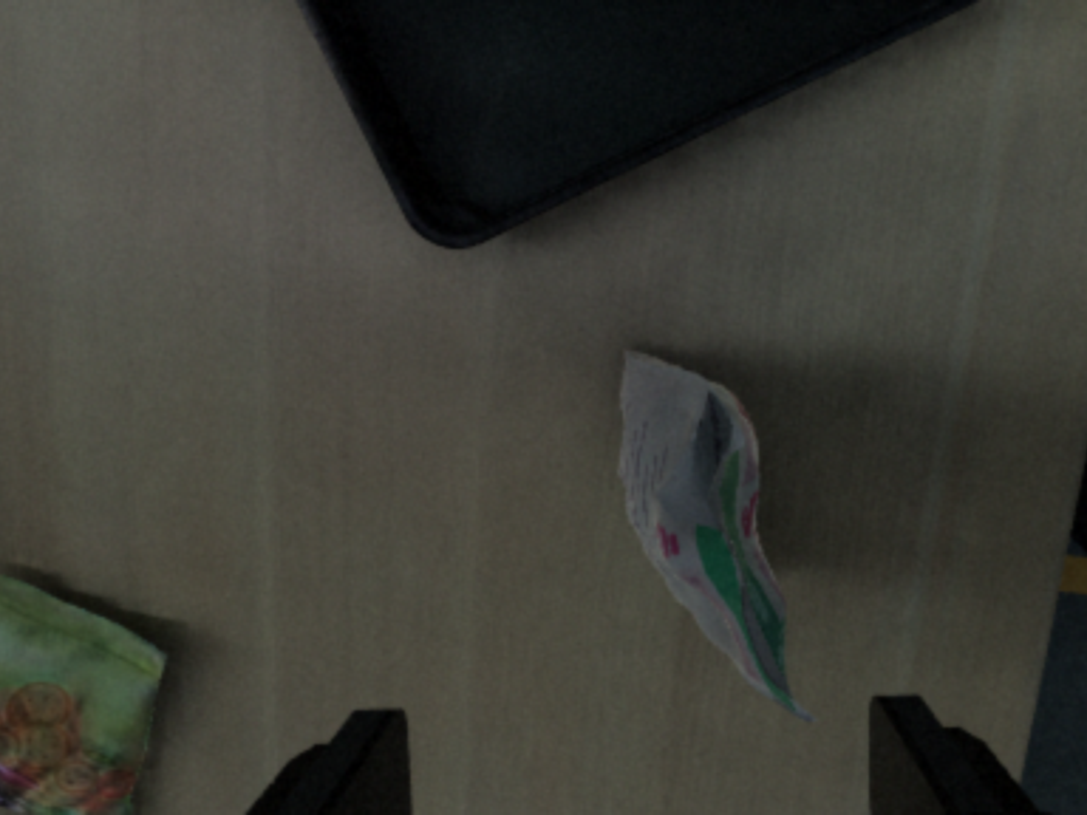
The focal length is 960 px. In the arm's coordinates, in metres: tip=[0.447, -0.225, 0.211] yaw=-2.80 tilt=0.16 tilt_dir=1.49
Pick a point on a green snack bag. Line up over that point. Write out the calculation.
Green snack bag: pixel (58, 677)
Spot straight below the gripper: (672, 501)
Error right in the picture ≈ -0.273 m
Error up in the picture ≈ -0.120 m
Picture right, in the arm's axes = (cos(yaw), sin(yaw)) = (cos(-2.80), sin(-2.80)) = (-0.942, -0.335)
Picture up, in the arm's axes = (-sin(yaw), cos(yaw)) = (0.335, -0.942)
Move = error right × picture right + error up × picture up = -0.273 × (-0.942, -0.335) + (-0.120) × (0.335, -0.942) = (0.217, 0.204) m
Target = tip + move = (0.447, -0.225) + (0.217, 0.204) = (0.664, -0.021) m
Distance to move = √(0.217² + 0.204²) = 0.298 m
Lined up before moving (within 0.02 m)? 0.298 ≥ 0.02, so no
